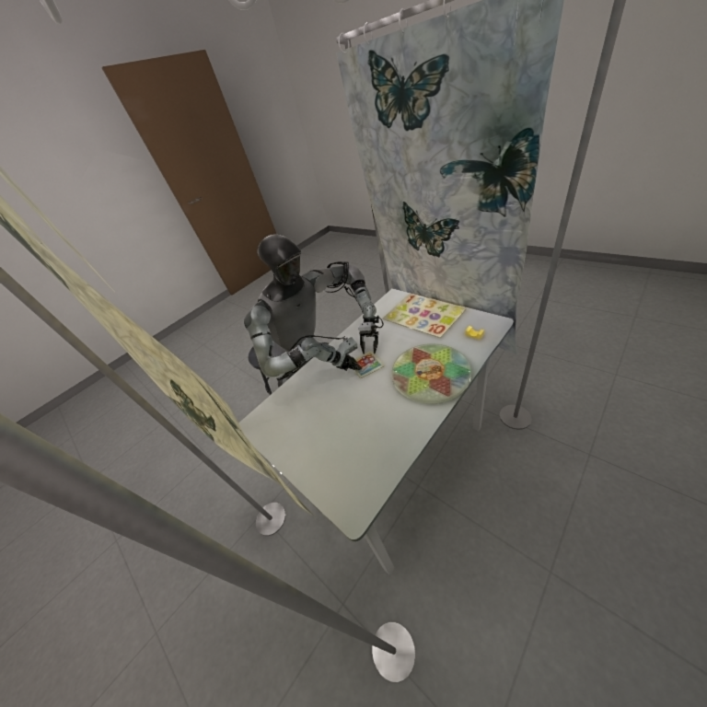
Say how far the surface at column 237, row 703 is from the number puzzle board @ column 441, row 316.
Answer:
around 1.68 metres
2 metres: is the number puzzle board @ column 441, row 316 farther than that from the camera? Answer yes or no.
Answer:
no
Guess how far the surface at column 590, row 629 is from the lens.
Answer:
around 1.07 metres
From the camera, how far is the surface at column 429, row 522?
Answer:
around 1.42 metres
